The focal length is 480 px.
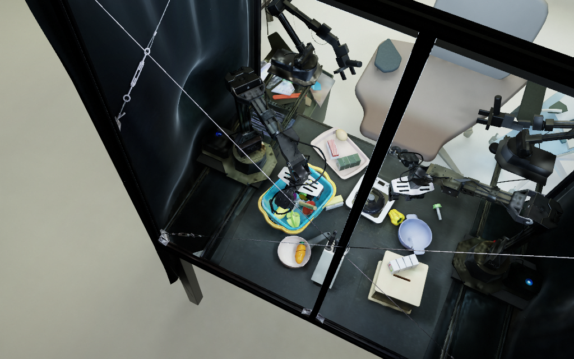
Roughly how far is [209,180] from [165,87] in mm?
607

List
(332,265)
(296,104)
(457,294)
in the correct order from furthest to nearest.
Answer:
(296,104)
(457,294)
(332,265)

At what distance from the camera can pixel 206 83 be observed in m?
1.708

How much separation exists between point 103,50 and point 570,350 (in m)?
1.294

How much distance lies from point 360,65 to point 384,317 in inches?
35.89

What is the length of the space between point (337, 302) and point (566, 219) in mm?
799

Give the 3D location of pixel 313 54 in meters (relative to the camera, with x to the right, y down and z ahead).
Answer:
(0.115, -0.540, 2.084)

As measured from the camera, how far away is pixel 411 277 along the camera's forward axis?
1594mm

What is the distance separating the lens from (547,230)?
1.319 m

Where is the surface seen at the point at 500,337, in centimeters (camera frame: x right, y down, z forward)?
(71.3, 52.6, 160.5)

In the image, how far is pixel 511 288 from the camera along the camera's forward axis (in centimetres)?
167.4

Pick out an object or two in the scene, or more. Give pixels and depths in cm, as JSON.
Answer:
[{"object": "periwinkle blue pot", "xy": [419, 240], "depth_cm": 177.7}]

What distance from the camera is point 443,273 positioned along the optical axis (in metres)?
1.724

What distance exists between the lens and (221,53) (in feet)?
5.319

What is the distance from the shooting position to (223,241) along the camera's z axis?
1739 mm

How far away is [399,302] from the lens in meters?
1.597

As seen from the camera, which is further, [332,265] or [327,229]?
[327,229]

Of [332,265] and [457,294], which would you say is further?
[457,294]
